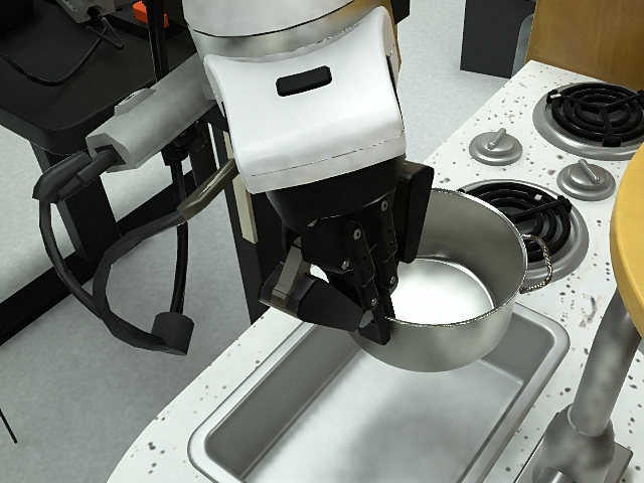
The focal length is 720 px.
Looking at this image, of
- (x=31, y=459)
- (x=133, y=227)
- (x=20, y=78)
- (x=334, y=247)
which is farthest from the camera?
(x=133, y=227)

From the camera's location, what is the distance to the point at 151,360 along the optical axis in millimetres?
1275

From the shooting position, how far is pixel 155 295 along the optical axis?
1394mm

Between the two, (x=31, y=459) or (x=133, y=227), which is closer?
(x=31, y=459)

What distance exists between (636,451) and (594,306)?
0.126m

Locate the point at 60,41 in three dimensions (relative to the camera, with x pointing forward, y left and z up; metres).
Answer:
(0.654, 0.239, 0.183)

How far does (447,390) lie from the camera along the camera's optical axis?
58.2 centimetres

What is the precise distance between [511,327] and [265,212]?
45.5cm

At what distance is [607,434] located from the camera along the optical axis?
0.384m

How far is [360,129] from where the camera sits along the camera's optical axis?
257 mm

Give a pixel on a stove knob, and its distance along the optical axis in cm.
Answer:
(589, 181), 65.2 cm

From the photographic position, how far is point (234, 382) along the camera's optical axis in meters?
0.530

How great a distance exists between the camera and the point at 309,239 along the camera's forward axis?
0.356 m

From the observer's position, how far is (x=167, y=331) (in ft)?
1.179

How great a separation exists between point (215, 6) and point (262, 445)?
0.370 m

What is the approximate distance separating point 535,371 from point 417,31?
1787 mm

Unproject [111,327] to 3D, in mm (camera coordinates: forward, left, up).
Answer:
(333, 98, -40)

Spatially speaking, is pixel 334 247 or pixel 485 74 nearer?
pixel 334 247
